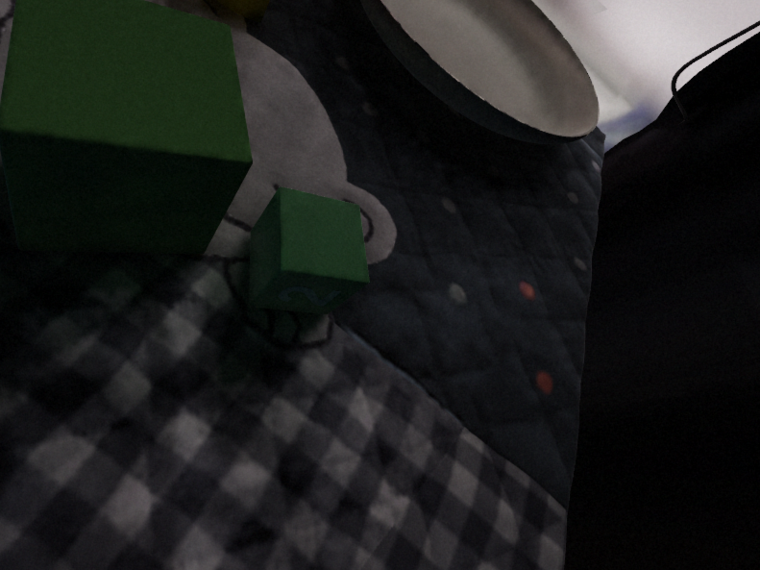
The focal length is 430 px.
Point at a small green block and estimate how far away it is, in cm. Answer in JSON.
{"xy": [284, 261], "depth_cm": 11.9}
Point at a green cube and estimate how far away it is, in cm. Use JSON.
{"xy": [143, 126], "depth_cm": 9.4}
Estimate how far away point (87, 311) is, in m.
0.118
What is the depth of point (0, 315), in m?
0.108
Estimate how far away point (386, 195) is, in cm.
19.7
